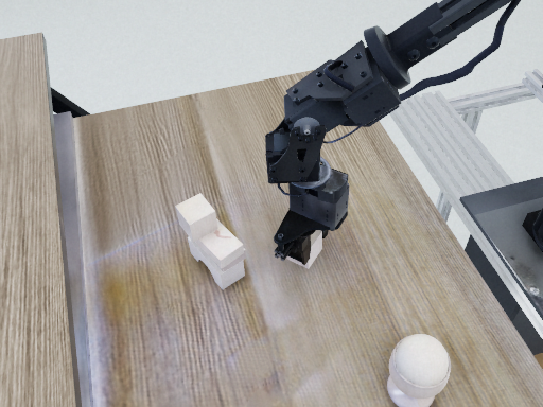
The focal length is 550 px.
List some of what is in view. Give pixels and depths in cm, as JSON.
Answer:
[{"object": "white block", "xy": [199, 213], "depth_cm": 53.1}, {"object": "flat wooden block", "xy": [228, 244], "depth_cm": 54.2}, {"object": "wooden egg cup", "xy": [417, 396], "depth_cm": 45.6}]

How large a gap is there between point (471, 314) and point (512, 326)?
4.0 cm

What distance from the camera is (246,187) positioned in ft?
2.221

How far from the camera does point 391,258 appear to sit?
1.969 feet

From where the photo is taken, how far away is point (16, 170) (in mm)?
516

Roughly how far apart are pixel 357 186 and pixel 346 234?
7.8 cm

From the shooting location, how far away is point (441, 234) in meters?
0.619

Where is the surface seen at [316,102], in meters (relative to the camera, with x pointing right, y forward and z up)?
(0.033, 0.405, 0.074)

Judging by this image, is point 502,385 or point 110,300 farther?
point 110,300

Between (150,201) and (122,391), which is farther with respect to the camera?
(150,201)

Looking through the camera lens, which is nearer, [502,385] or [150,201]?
[502,385]

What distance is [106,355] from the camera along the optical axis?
1.755 feet

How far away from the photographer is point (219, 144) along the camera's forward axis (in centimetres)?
72.9

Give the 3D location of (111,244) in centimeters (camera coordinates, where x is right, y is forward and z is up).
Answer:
(-18.0, 62.5, -4.6)

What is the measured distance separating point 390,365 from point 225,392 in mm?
153

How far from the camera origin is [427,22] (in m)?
0.376

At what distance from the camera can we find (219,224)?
1.834ft

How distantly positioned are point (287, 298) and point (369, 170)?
8.33 inches
